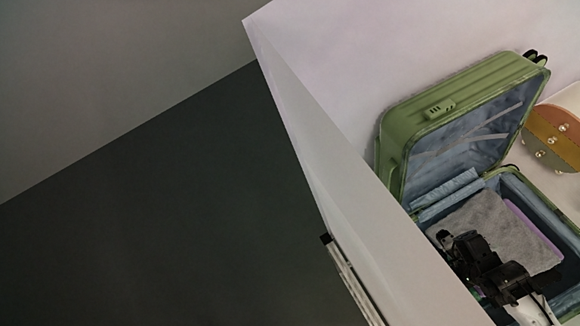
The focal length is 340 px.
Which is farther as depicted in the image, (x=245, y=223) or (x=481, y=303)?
(x=245, y=223)

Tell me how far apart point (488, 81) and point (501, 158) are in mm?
394

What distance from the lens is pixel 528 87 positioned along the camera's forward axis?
2.872 ft

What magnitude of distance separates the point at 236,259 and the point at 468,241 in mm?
1531

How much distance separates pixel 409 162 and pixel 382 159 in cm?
15.9

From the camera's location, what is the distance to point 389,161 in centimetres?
84.7

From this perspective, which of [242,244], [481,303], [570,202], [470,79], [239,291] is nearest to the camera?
[470,79]

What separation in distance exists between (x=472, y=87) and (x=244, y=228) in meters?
1.608

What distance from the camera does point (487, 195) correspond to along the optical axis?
1.037 metres

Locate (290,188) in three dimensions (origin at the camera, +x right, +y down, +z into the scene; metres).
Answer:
(0.002, 0.163, 2.169)

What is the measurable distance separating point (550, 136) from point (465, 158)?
0.251 metres

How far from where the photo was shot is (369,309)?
109.2 cm

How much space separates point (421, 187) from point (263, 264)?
3.850ft

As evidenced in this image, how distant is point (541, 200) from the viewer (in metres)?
1.004

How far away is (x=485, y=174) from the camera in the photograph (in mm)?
1059

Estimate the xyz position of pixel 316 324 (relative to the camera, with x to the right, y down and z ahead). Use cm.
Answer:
(13.7, 85.2, 177.2)

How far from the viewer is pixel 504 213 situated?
1.002 meters

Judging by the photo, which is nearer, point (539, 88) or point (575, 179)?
point (539, 88)

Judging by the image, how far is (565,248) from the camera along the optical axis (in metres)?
1.014

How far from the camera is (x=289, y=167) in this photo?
7.355ft

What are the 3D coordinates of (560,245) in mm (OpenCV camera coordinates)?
(822, 251, 1023)

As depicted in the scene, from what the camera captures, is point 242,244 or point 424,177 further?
point 242,244

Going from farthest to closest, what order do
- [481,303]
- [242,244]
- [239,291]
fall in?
[242,244] > [239,291] > [481,303]
